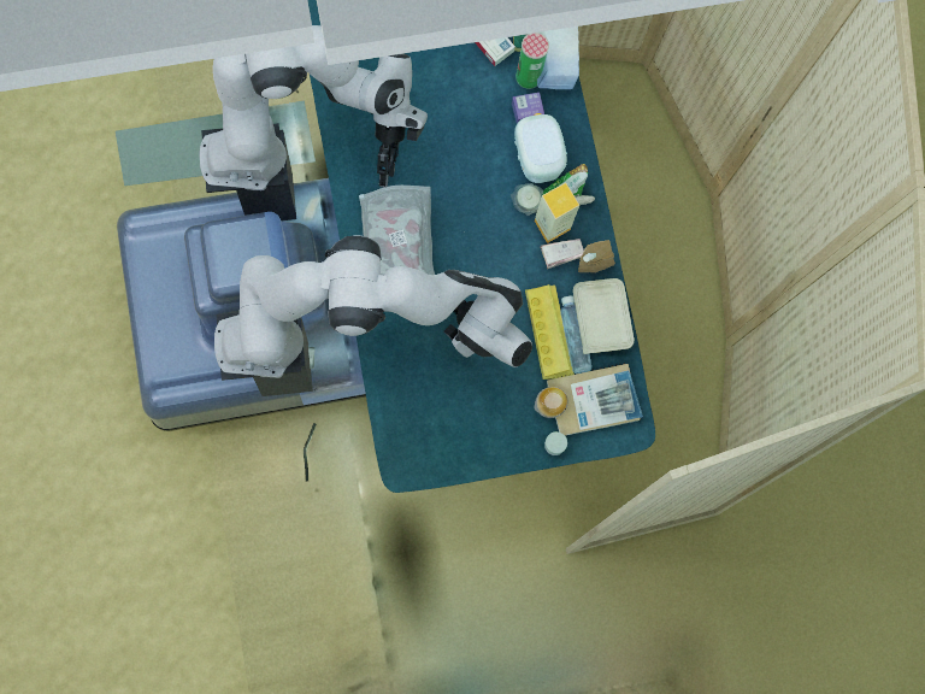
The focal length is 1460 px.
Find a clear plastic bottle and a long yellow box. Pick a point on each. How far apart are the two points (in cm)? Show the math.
Clear plastic bottle: pixel (576, 343), depth ~ 368.7 cm
Long yellow box: pixel (545, 322), depth ~ 372.4 cm
Offset across the image ~ 9.5 cm
Depth offset = 372.4 - 368.7 = 3.7 cm
Distance = sqrt(offset across the image**2 + depth offset**2) = sqrt(9.5**2 + 3.7**2) = 10.2 cm
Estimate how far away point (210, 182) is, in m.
3.781
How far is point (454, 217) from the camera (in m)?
3.800
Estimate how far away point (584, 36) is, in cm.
455.8
